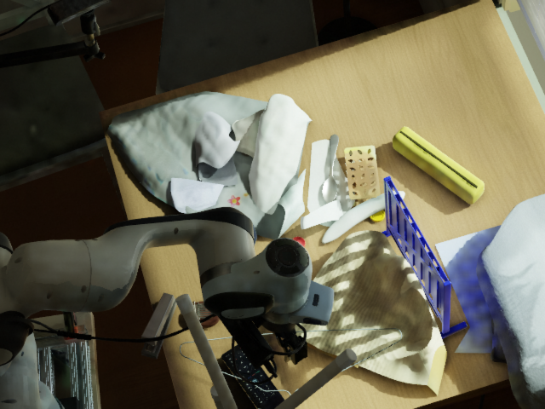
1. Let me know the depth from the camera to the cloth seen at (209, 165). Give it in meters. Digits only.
2.99
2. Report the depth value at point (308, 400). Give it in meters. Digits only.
2.74
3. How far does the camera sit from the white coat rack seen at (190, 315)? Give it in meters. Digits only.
1.74
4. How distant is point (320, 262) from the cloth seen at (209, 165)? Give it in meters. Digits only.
0.33
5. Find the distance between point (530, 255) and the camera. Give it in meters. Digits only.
2.76
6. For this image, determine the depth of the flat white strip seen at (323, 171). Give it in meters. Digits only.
2.98
